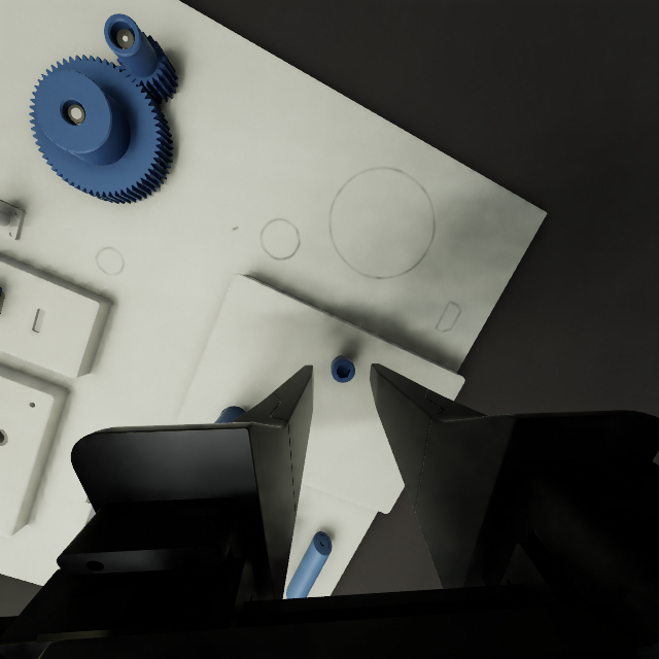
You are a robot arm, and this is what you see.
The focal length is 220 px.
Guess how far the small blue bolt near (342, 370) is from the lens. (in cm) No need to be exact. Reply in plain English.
About 12 centimetres from the camera.

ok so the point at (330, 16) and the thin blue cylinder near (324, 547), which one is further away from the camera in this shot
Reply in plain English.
The thin blue cylinder near (324, 547) lies farther out.

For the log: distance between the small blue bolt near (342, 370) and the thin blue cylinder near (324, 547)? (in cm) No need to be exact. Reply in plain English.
Looks like 14 centimetres.

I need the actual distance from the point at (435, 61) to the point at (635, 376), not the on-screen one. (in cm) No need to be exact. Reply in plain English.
Best guess: 25 centimetres.

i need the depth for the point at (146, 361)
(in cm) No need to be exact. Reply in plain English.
14 centimetres from the camera.

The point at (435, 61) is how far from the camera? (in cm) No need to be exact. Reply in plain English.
13 centimetres.

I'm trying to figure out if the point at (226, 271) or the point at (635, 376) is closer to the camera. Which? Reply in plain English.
The point at (226, 271) is closer.

